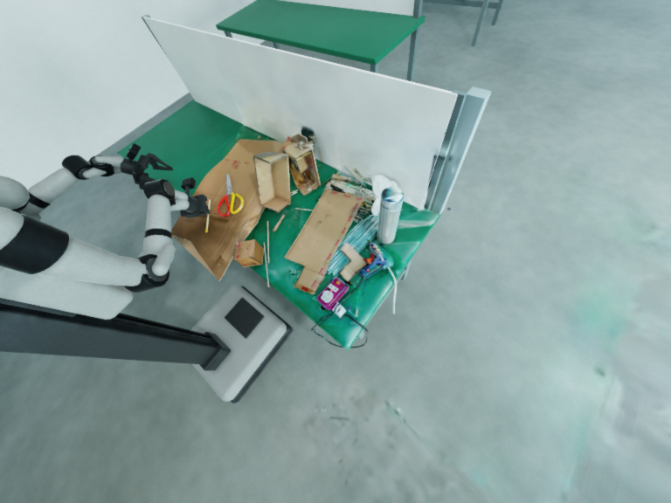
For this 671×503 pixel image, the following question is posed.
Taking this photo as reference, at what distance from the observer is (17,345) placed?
568 millimetres

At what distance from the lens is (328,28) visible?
5.866ft

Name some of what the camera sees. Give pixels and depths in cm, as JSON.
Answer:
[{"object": "open brown cardboard box", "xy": [275, 174], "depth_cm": 97.0}, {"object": "flat brown cardboard sheet", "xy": [336, 213], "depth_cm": 93.0}, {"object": "small brown cardboard box", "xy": [245, 255], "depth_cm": 85.2}, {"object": "purple power strip", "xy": [336, 288], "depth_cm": 77.6}, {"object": "small brown cardboard offcut", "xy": [354, 267], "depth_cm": 83.4}]

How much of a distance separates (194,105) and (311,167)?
1215mm

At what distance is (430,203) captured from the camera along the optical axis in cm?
86.2

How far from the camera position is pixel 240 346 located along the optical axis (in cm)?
129.2

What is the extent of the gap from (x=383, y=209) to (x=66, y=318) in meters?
0.917

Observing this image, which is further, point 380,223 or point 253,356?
point 253,356

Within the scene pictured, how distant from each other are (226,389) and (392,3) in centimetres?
269.6

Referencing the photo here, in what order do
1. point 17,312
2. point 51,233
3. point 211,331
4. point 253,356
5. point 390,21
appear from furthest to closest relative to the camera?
point 390,21 → point 211,331 → point 253,356 → point 17,312 → point 51,233

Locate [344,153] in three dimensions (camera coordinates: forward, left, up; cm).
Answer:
(96.2, -3.7, 40.1)

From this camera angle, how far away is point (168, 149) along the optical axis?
136.9 centimetres

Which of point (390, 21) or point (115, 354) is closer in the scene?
point (115, 354)

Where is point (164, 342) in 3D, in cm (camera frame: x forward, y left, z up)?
(92.5, 67.0, -35.8)

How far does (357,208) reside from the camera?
0.911 m

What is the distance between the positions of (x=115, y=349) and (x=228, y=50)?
1194 mm

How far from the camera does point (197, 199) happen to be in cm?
89.0

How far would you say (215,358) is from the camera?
47.34 inches
